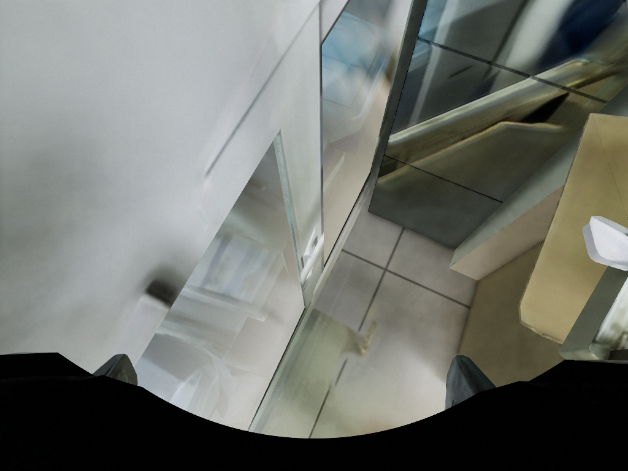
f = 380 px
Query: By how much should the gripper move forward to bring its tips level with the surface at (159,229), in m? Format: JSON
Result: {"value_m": 0.074}
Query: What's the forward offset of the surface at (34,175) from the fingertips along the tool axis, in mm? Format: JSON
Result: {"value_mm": 26}
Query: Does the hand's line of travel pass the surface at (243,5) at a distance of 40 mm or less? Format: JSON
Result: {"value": false}
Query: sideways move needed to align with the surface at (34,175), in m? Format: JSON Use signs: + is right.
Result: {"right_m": -0.069}
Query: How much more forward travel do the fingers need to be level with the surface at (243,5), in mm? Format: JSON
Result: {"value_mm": 121}
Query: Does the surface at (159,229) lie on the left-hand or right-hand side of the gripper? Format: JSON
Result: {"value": "left"}
